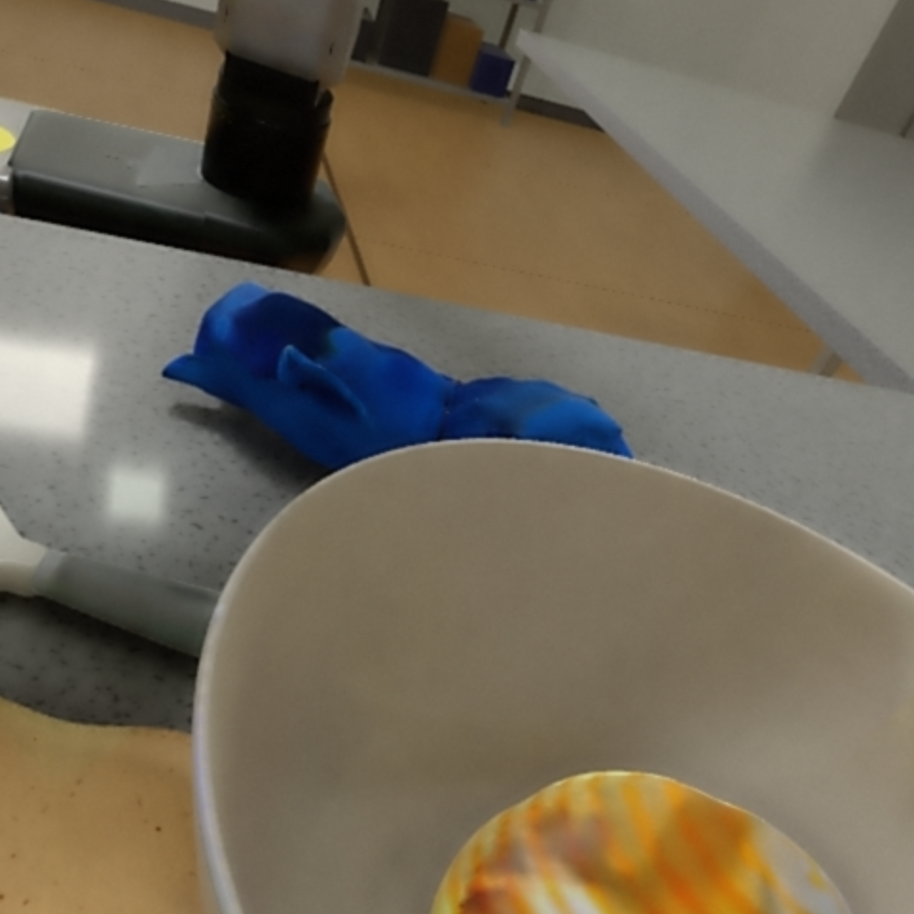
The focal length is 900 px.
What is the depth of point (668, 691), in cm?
25.5
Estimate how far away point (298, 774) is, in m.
0.210
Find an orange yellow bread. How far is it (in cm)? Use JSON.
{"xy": [658, 850], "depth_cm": 19.8}
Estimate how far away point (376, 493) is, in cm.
20.7
